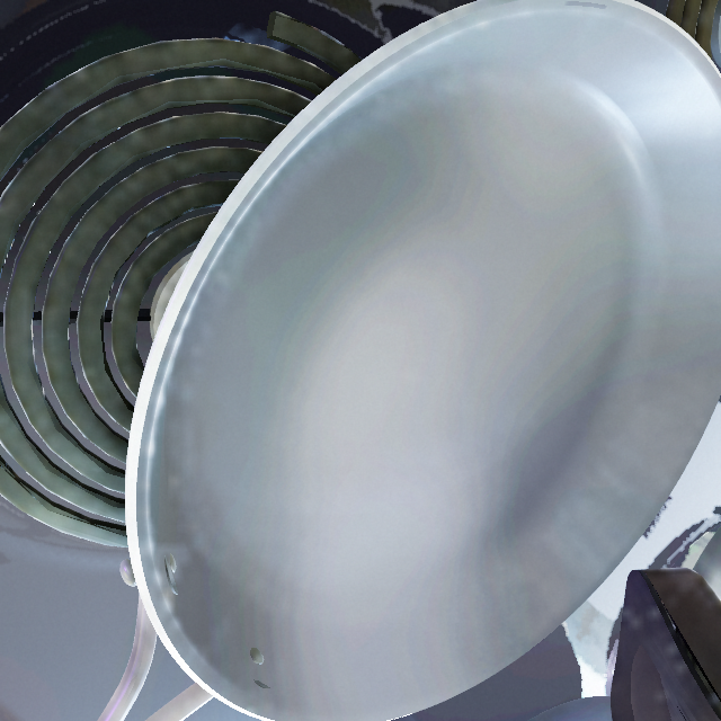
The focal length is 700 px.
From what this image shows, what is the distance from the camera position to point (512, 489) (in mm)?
340

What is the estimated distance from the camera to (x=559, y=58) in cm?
23.2

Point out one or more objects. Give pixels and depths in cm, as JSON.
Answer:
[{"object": "silver pan", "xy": [343, 493], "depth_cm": 27.9}]

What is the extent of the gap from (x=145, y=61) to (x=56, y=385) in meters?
0.09

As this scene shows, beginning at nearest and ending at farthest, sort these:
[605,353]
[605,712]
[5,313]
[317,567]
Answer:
[5,313] → [317,567] → [605,353] → [605,712]

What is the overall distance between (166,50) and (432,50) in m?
0.07

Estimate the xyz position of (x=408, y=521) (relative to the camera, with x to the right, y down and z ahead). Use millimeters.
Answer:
(21, 70, 307)

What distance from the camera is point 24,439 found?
0.20 metres

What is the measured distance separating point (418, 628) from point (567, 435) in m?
0.12

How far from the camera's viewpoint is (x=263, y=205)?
0.21 meters

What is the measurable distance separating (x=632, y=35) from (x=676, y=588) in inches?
7.99

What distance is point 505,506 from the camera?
0.34m

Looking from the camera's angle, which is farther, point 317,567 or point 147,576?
point 317,567

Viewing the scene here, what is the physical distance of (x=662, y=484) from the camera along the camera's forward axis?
1.119ft

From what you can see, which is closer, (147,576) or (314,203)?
(147,576)

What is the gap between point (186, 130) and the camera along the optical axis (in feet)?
0.64

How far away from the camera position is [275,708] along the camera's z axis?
248 mm

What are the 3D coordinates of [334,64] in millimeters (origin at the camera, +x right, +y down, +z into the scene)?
(-8, -89, 211)
